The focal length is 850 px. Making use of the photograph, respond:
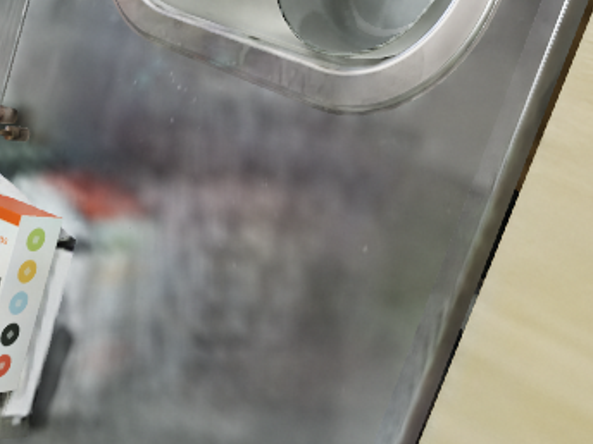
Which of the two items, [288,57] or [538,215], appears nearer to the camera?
[538,215]

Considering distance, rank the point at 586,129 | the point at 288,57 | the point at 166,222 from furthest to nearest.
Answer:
1. the point at 166,222
2. the point at 288,57
3. the point at 586,129

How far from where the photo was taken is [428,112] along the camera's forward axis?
554 mm

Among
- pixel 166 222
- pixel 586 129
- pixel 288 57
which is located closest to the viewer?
pixel 586 129

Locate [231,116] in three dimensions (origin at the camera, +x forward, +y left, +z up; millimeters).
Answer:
(658, 50, 82)

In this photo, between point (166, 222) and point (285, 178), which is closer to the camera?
point (285, 178)

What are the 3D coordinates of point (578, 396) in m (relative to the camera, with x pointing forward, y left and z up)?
(0.486, -0.157, -0.097)

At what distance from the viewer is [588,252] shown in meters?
0.484

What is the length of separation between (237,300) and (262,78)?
16.9 centimetres

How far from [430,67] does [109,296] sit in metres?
0.353

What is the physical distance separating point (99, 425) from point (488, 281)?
389mm

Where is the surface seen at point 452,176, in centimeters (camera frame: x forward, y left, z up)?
(54.2, -9.8, 2.9)

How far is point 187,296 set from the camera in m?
0.681

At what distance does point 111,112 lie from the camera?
0.746m

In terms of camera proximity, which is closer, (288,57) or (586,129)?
(586,129)

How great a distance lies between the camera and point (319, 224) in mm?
604

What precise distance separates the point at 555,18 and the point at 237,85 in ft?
0.823

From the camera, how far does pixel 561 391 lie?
1.613 feet

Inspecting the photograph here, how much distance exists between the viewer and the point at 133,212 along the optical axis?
723 millimetres

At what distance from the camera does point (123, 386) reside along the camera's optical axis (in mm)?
724

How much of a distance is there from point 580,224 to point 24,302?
1.560 ft

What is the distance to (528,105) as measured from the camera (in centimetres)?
51.4

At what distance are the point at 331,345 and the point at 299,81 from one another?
0.189 meters
